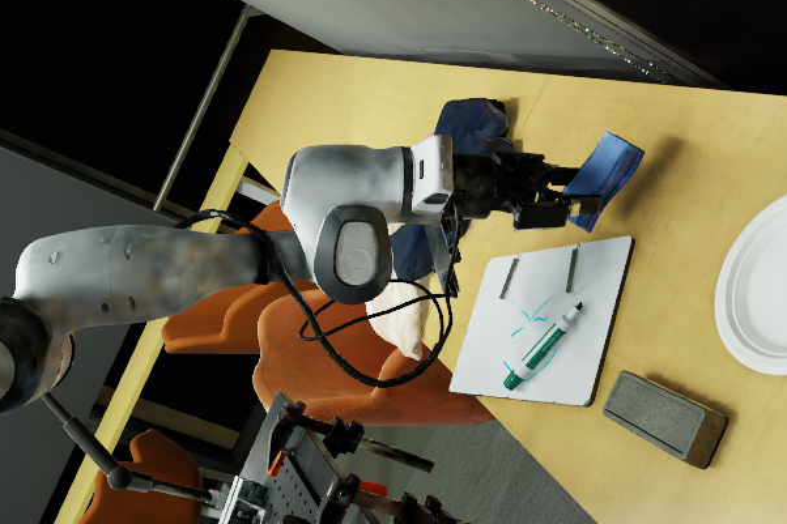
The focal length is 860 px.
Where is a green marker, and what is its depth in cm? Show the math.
Pixel: (534, 357)
Endpoints: (517, 375), (581, 304)
Size in the image = √((581 - 517)² + (375 - 304)²) = 96 px
Physical size ≈ 11.8 cm
Depth = focal length · physical size / size in the image = 860 · 11.8 / 96 = 105.7 cm
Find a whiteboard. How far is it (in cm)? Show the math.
Pixel: (493, 327)
Endpoints: (520, 401), (560, 247)
Size in the image = √((560 - 520)² + (401 - 247)²) = 159 px
Physical size ≈ 20.2 cm
Depth = focal length · physical size / size in the image = 860 · 20.2 / 159 = 109.3 cm
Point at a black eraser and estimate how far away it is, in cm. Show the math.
Pixel: (668, 418)
Endpoints: (652, 443), (677, 393)
Size in the image = √((677 - 652)² + (443 - 393)²) = 56 px
Physical size ≈ 5.1 cm
Depth = focal length · physical size / size in the image = 860 · 5.1 / 56 = 78.3 cm
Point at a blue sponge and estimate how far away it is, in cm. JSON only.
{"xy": [592, 175], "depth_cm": 97.6}
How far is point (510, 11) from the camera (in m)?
1.278
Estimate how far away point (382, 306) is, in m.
1.471
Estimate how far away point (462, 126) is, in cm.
139.0
